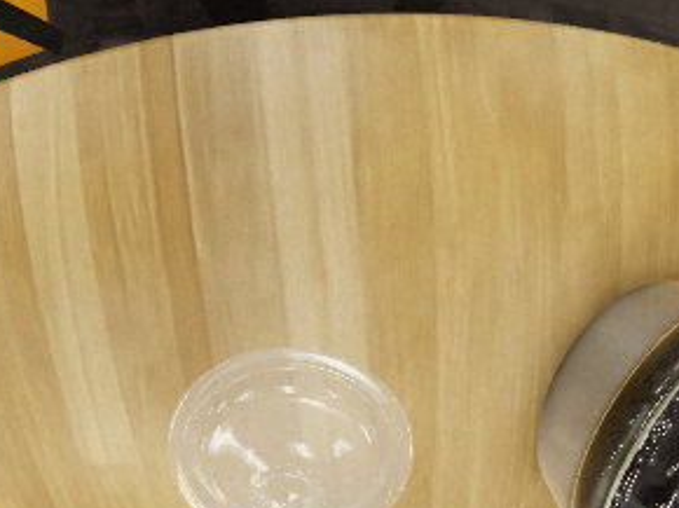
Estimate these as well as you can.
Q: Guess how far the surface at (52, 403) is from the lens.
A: Roughly 15.9cm from the viewpoint.
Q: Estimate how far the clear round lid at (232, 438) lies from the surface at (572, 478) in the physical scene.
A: Approximately 12.1cm.
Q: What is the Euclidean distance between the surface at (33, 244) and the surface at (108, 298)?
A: approx 3.7cm
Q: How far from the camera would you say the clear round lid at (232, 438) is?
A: It's about 14.8cm away.
